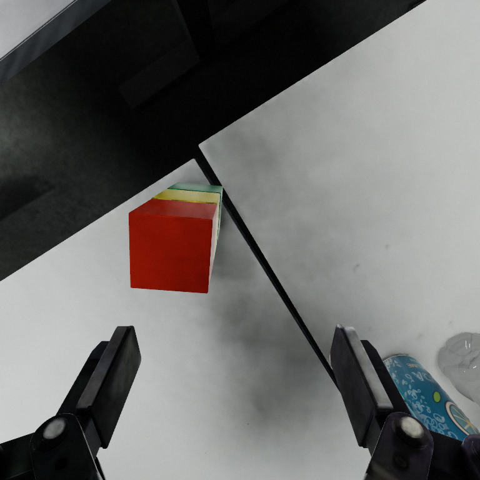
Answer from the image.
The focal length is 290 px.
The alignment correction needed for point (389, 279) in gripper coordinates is 185 mm right and 106 mm down.
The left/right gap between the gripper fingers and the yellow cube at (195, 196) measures 34 mm left.
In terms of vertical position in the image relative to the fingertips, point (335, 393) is further down.
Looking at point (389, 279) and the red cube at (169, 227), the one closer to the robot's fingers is the red cube at (169, 227).
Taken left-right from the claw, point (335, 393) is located 136 mm right.
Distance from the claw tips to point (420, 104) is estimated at 297 mm.
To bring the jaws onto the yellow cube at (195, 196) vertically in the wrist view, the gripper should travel 21 mm up.
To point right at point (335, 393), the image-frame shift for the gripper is down.
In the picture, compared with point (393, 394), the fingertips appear higher.
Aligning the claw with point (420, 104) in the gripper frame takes 185 mm right and 87 mm up.
